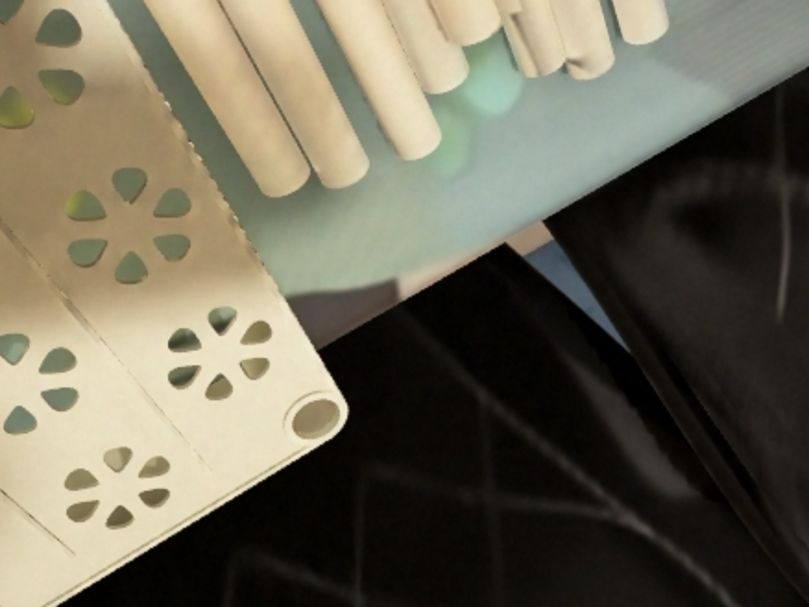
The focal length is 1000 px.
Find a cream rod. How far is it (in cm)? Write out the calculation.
Location: (362, 8)
Opposite edges: (338, 42), (387, 17)
Size in pixels = sqrt((387 - 338)^2 + (42 - 17)^2) = 55 px
Real size: about 1.5 cm
Distance = focal length * real size / size in pixels = 1000 * 1.5 / 55 = 27.3 cm
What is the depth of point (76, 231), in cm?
22.2
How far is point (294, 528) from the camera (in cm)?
43.4
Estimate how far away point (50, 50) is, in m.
0.20
